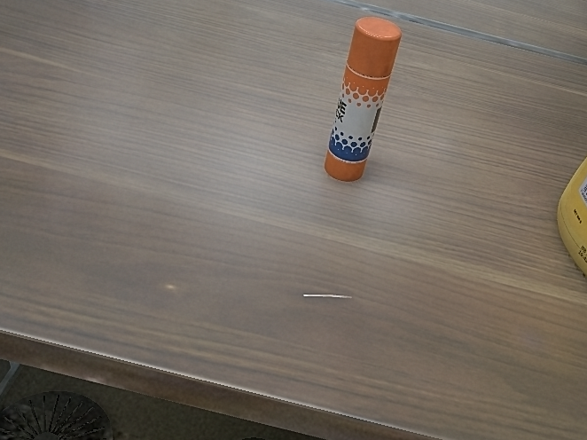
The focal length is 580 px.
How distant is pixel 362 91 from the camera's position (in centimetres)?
34.1

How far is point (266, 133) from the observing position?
16.37 inches

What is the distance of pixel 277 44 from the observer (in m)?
0.516

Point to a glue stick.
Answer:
(363,90)

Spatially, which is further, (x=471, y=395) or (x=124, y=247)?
(x=124, y=247)

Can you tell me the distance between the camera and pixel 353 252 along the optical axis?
0.341 meters

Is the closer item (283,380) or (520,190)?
(283,380)

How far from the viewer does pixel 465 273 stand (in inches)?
13.43

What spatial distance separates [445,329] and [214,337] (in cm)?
12.1

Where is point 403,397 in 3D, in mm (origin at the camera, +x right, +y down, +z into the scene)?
(52, 84, 275)

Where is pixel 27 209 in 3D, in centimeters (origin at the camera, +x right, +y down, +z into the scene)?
(-14.3, -0.6, 33.2)

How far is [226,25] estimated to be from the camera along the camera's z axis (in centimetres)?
52.9

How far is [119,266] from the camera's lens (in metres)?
0.311

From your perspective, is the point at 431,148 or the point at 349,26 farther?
the point at 349,26

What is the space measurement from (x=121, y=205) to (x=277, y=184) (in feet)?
0.310

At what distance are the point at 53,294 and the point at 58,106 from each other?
6.42 inches

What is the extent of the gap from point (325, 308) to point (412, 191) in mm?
124

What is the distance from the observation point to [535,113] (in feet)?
1.630
